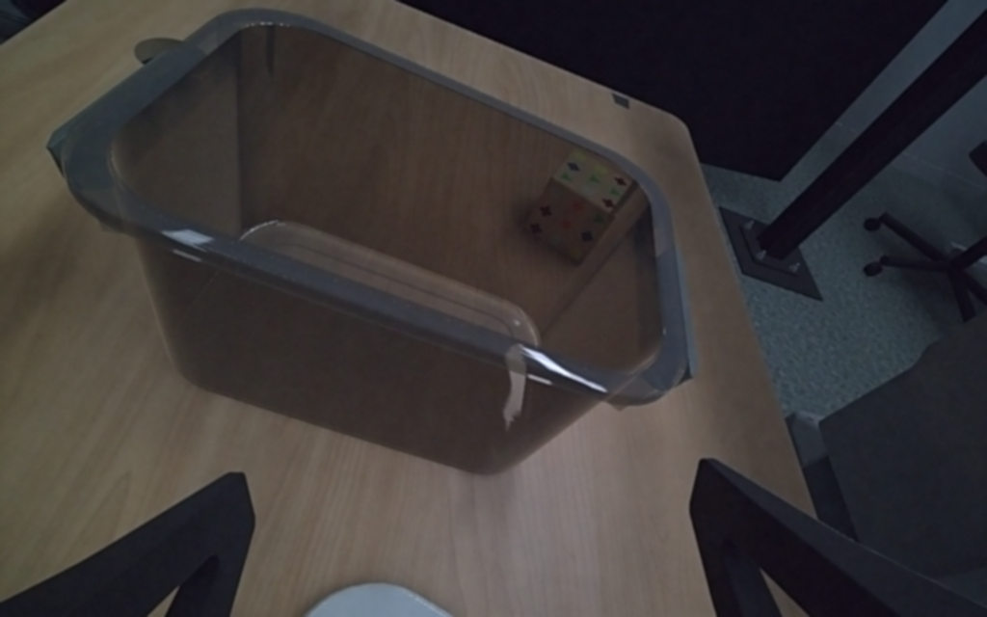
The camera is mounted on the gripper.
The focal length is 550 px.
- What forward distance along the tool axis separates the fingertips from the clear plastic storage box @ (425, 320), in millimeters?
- Around 81 millimeters forward.
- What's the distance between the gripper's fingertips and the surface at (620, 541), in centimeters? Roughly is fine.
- That's about 23 centimeters.
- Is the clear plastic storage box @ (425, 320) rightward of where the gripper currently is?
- No.
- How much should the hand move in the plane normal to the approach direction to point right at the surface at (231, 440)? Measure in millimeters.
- It's 120 millimeters to the left and 93 millimeters down in the gripper's frame.
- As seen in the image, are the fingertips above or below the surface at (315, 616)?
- In the image, the fingertips are above the surface at (315, 616).
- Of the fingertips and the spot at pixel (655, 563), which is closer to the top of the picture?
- The fingertips are nearer the top of the picture than the spot at pixel (655, 563).
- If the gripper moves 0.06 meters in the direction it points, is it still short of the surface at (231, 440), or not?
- Yes.
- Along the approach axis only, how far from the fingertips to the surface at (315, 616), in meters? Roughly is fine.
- The surface at (315, 616): 0.06 meters.
